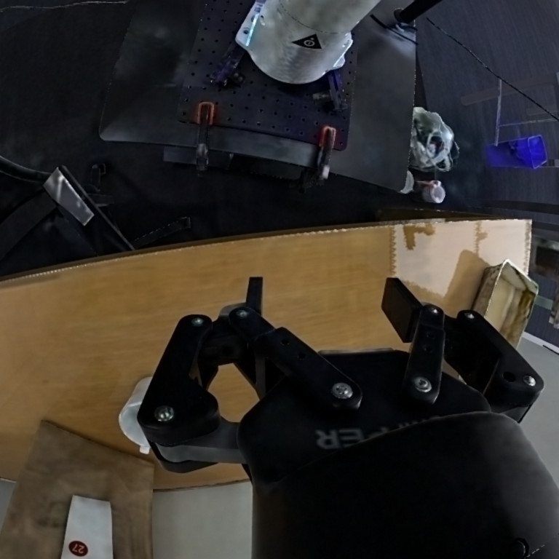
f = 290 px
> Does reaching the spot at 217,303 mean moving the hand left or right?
The answer is left.
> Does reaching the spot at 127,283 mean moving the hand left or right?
The answer is left.
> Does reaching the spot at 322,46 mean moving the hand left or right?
The answer is right.
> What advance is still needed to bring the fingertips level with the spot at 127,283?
The spot at 127,283 is 0.206 m ahead.
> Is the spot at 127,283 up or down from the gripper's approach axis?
You'd move down.
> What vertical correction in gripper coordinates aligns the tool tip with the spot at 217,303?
The gripper should go 0.140 m down.
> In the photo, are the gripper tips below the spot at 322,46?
Yes.
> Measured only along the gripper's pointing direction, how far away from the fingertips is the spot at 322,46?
Around 0.236 m forward.
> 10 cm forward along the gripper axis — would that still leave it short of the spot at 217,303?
yes
